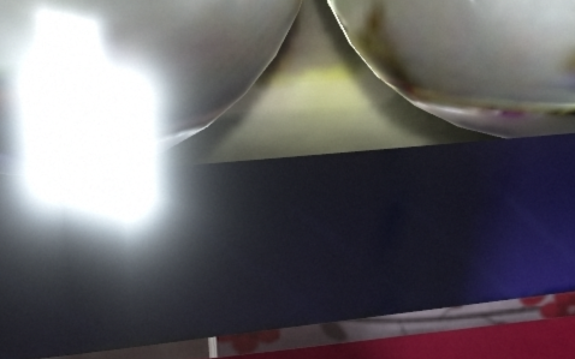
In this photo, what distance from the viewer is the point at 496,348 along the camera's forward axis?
0.466 ft

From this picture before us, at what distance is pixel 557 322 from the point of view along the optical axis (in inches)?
5.92

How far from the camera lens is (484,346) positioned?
5.63 inches

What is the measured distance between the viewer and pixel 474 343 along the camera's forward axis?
0.144m

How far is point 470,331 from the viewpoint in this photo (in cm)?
14.8

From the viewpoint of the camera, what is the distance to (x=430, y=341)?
145mm

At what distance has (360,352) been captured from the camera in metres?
0.142

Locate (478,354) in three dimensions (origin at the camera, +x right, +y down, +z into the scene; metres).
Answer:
(0.038, 0.035, 0.140)

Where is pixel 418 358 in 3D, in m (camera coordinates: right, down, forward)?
(0.026, 0.036, 0.140)

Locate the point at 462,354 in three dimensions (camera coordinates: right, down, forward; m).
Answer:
(0.035, 0.035, 0.141)

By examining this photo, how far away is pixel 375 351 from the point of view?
0.142 m

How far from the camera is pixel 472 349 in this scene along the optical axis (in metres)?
0.142
